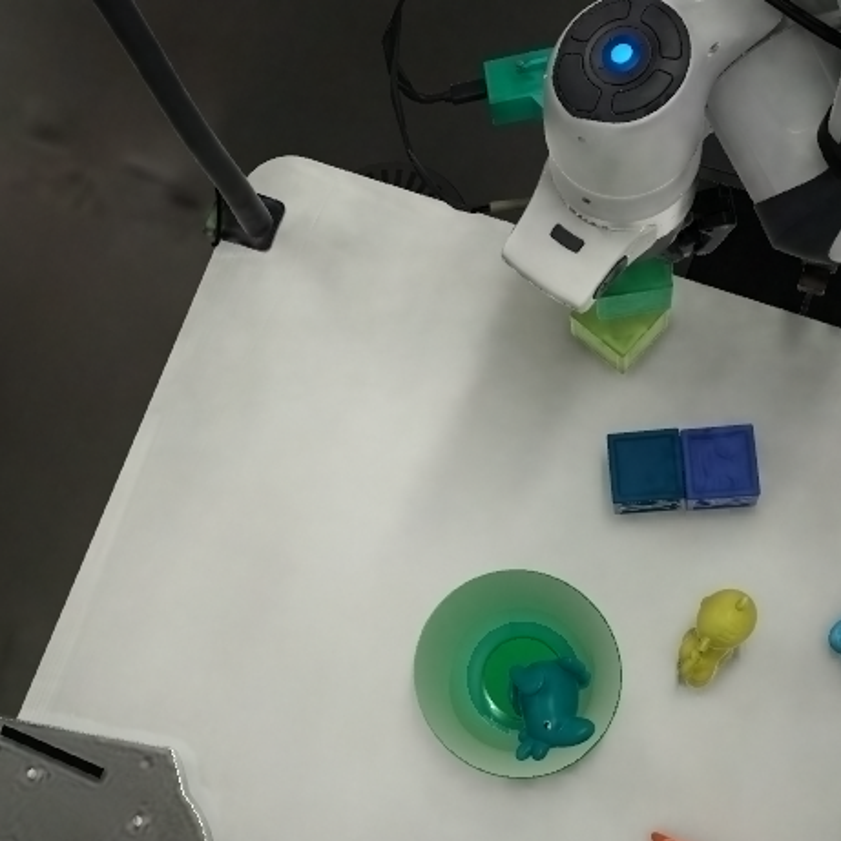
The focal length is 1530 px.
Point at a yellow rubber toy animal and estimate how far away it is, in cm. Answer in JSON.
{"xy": [710, 652], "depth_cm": 112.9}
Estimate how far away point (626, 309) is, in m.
1.116
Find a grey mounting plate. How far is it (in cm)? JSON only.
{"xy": [31, 812], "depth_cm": 123.9}
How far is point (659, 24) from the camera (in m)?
0.769
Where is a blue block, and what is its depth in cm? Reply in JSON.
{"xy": [643, 484], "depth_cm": 115.4}
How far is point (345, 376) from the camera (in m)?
1.276
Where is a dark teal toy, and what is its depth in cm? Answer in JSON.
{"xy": [537, 699], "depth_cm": 113.2}
